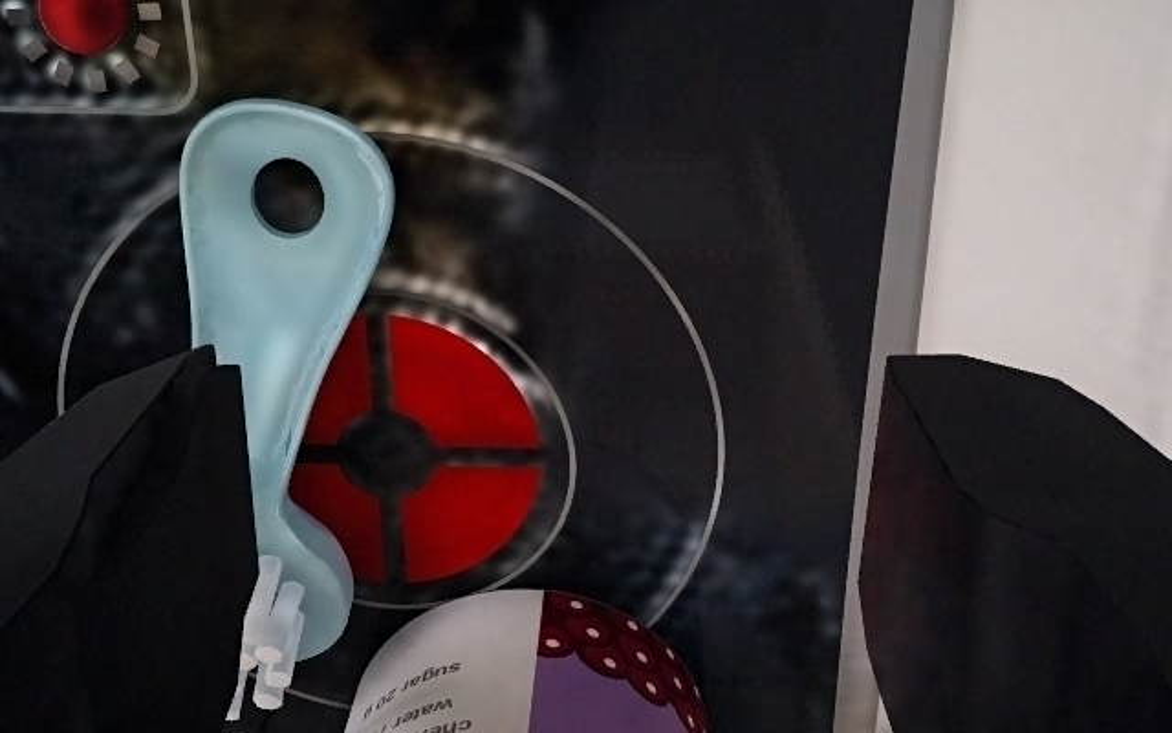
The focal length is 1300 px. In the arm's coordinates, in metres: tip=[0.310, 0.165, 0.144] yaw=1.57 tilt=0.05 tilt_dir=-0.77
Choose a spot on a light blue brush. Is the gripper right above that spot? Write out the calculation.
Light blue brush: pixel (257, 275)
Going straight down, the gripper lands at: (591, 164)
Gap right in the image ≈ -0.050 m
Gap up in the image ≈ -0.017 m
Image right, in the arm's axes = (cos(yaw), sin(yaw)) = (cos(1.57), sin(1.57)) = (0.001, 1.000)
Image up, in the arm's axes = (-sin(yaw), cos(yaw)) = (-1.000, 0.001)
Move = gap right × image right + gap up × image up = -0.050 × (0.001, 1.000) + (-0.017) × (-1.000, 0.001) = (0.017, -0.050) m
New position = tip + move = (0.310, 0.165) + (0.017, -0.050) = (0.327, 0.115) m
Length of the move = √(0.017² + (-0.050)²) = 0.053 m
Lined up (within 0.02 m)? 0.053 ≥ 0.02, so no
